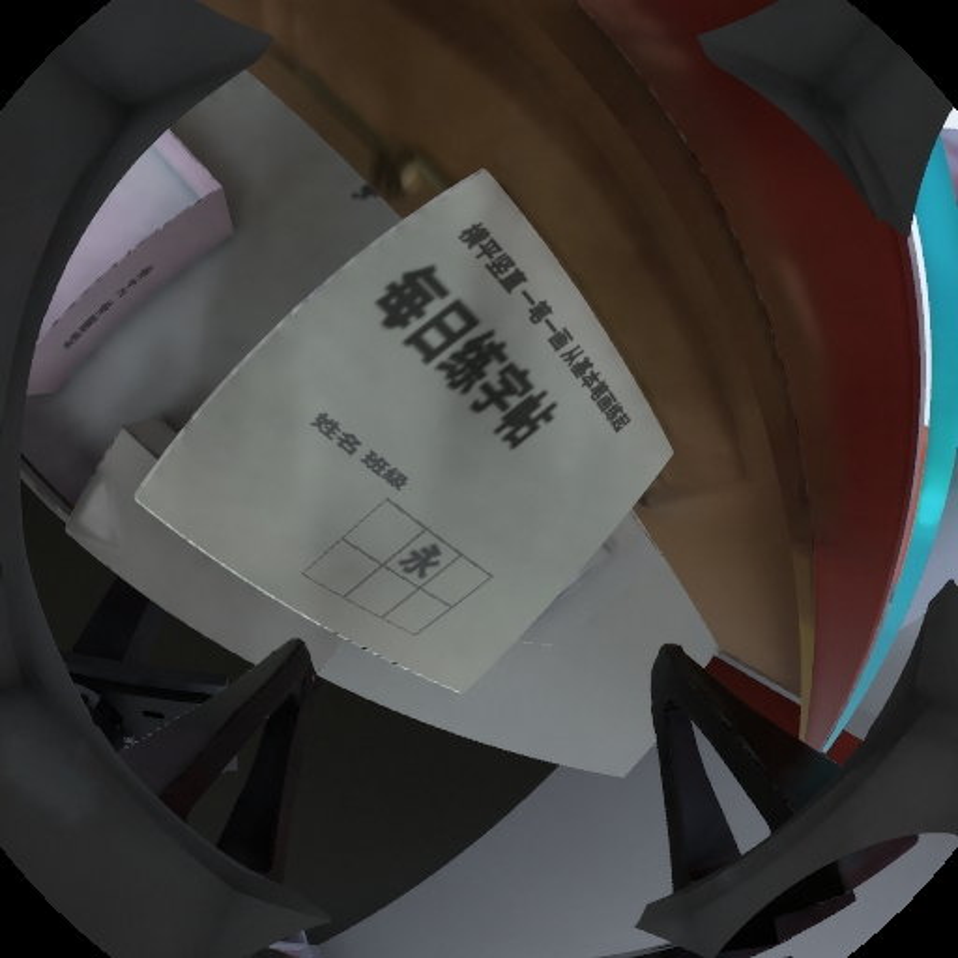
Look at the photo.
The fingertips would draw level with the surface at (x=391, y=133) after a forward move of seventeen centimetres.
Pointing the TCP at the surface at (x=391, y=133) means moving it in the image up.
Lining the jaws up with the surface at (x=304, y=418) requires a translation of seven centimetres left and four centimetres up.
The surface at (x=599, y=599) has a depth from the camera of thirty-one centimetres.
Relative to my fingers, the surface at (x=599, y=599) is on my right.
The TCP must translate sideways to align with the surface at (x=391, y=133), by five centimetres left.
